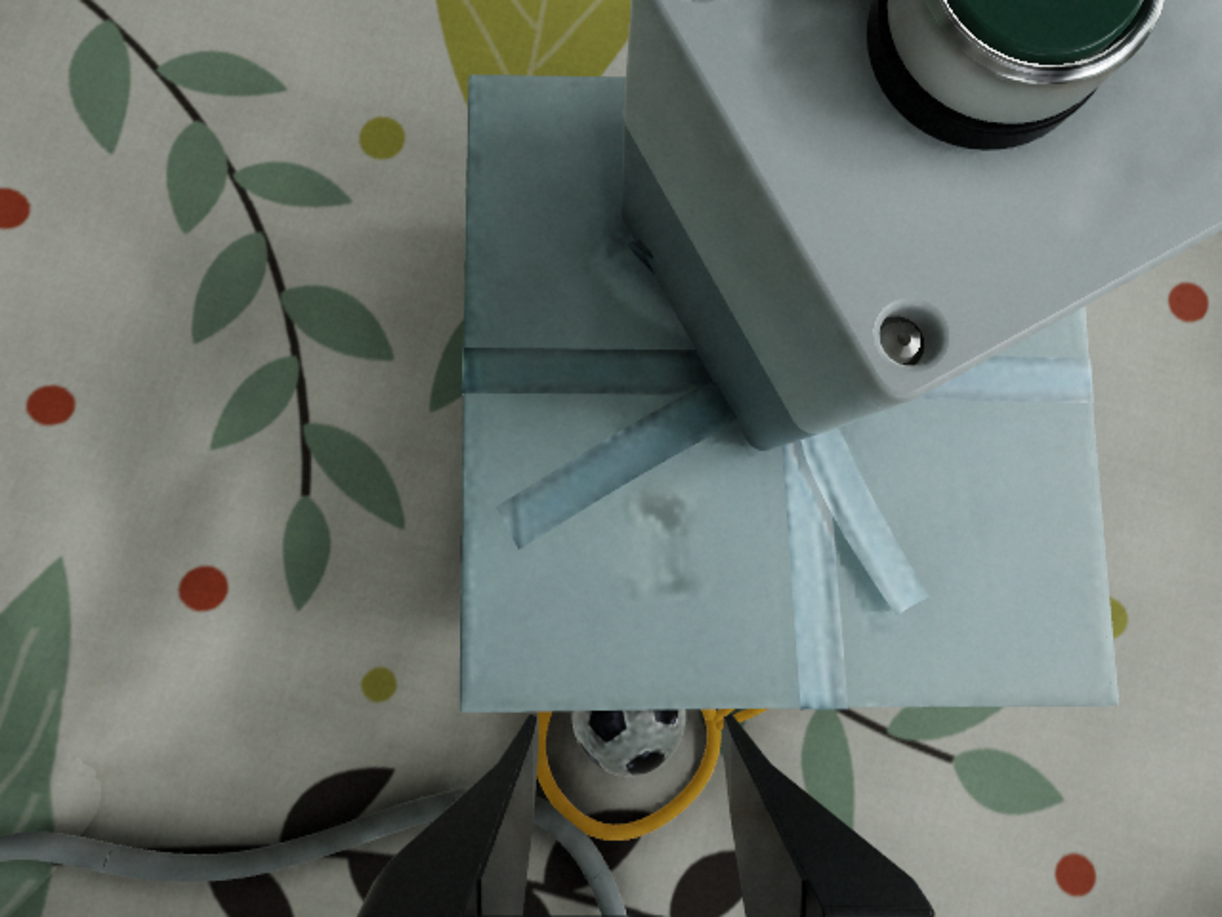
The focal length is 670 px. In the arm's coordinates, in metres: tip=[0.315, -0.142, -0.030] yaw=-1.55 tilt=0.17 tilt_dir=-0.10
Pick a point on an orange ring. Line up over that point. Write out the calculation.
Orange ring: at (556, 801)
Where the gripper would land: (627, 712)
Gap right in the image ~ -0.023 m
Gap up in the image ~ -0.025 m
Image right, in the arm's axes = (cos(yaw), sin(yaw)) = (cos(-1.55), sin(-1.55)) = (0.021, -1.000)
Image up, in the arm's axes = (-sin(yaw), cos(yaw)) = (1.000, 0.021)
Move = gap right * image right + gap up * image up = -0.023 * (0.021, -1.000) + (-0.025) * (1.000, 0.021) = (-0.025, 0.022) m
New position = tip + move = (0.315, -0.142) + (-0.025, 0.022) = (0.290, -0.120) m
Length of the move = sqrt((-0.025)**2 + 0.022**2) = 0.033 m
Lined up before moving (within 0.02 m)? 0.033 >= 0.02, so no
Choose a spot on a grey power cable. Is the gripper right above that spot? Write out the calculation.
Grey power cable: at (310, 849)
Where the gripper would land: (627, 712)
Gap right in the image ~ -0.099 m
Gap up in the image ~ -0.038 m
Image right, in the arm's axes = (cos(yaw), sin(yaw)) = (cos(-1.55), sin(-1.55)) = (0.021, -1.000)
Image up, in the arm's axes = (-sin(yaw), cos(yaw)) = (1.000, 0.021)
Move = gap right * image right + gap up * image up = -0.099 * (0.021, -1.000) + (-0.038) * (1.000, 0.021) = (-0.040, 0.098) m
New position = tip + move = (0.315, -0.142) + (-0.040, 0.098) = (0.275, -0.044) m
Length of the move = sqrt((-0.040)**2 + 0.098**2) = 0.106 m
Lined up (within 0.02 m)? 0.106 >= 0.02, so no
